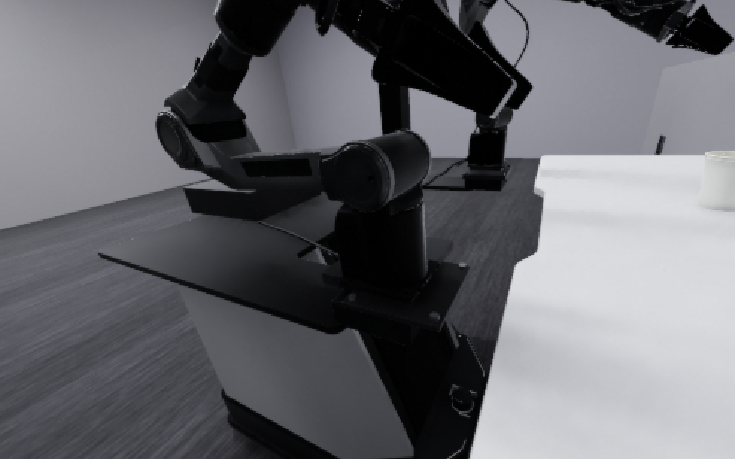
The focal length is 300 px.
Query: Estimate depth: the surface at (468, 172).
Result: 817 mm
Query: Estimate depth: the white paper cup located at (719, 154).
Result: 464 mm
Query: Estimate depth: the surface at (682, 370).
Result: 199 mm
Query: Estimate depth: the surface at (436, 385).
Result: 817 mm
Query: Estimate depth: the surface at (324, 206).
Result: 783 mm
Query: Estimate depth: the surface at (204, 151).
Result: 396 mm
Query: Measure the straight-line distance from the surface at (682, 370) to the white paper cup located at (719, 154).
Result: 506 mm
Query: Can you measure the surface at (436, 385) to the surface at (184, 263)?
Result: 701 mm
